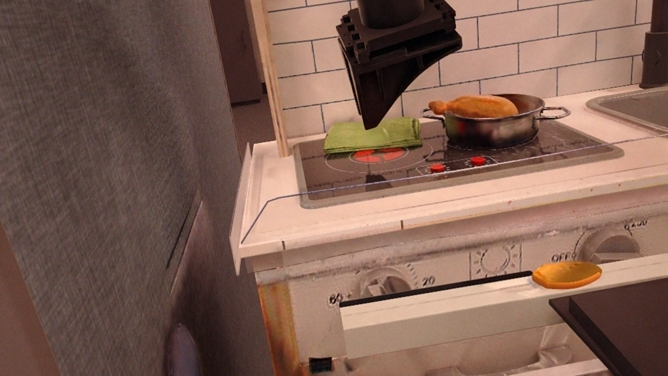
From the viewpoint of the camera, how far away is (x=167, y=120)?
0.573 meters

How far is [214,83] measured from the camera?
1.022 m

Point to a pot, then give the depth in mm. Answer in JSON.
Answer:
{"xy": [477, 128], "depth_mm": 493}

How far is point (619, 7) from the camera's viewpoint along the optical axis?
2.090 ft

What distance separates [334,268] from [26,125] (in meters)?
0.231

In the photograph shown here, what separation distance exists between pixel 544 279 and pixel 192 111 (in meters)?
0.565

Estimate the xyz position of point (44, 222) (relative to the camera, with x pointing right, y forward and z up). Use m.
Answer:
(-0.146, 0.265, -0.017)

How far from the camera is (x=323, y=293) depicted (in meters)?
0.413

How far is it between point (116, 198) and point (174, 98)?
0.279 meters

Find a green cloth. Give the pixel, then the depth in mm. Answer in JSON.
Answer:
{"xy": [352, 133], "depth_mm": 585}

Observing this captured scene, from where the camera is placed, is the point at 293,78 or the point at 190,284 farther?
the point at 293,78

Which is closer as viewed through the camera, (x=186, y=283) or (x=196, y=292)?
(x=186, y=283)

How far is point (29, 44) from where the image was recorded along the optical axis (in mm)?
281

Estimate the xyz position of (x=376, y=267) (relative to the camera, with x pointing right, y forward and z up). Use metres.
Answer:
(0.033, 0.411, -0.062)

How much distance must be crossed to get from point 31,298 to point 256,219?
0.531 feet

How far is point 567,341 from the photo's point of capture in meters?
0.453

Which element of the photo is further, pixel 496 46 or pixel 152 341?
pixel 496 46

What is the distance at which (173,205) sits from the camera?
534 millimetres

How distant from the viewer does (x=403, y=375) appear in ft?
1.460
